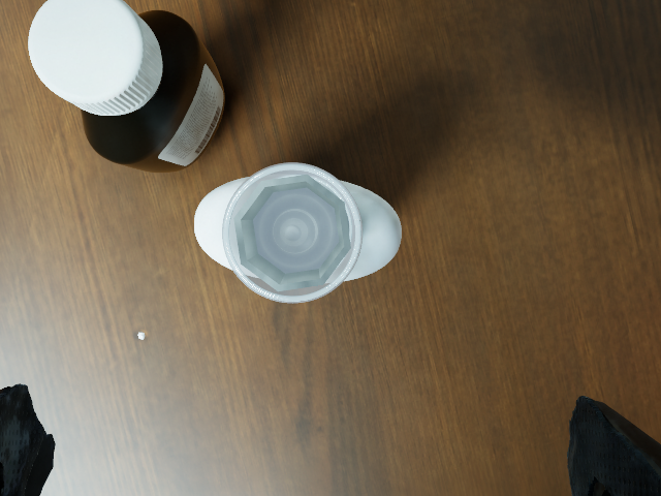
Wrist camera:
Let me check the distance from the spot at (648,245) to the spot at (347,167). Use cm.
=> 14.3 centimetres
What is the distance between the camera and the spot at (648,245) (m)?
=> 0.269 metres
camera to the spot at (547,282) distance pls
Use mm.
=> 269 millimetres
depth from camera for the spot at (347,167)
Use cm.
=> 26.3 centimetres
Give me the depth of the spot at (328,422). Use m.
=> 0.269 metres
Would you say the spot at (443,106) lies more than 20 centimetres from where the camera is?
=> yes
